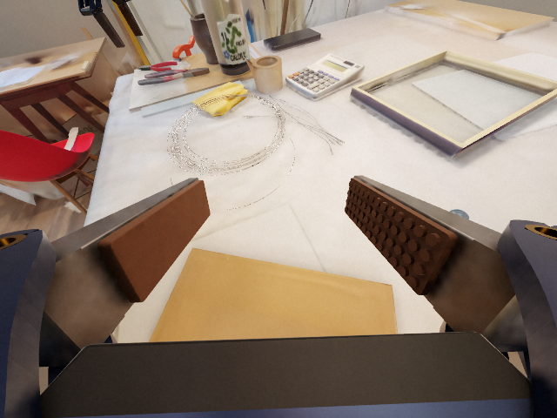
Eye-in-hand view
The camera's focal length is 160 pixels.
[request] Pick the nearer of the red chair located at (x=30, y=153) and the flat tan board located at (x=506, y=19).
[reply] the flat tan board
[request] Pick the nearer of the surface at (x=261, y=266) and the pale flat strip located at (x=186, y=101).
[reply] the surface at (x=261, y=266)
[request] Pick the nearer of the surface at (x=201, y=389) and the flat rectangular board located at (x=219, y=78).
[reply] the surface at (x=201, y=389)
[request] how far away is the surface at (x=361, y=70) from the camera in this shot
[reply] 36.1 centimeters
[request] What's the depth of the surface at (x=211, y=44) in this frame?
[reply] 41.9 centimeters
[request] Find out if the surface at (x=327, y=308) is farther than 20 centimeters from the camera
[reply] no
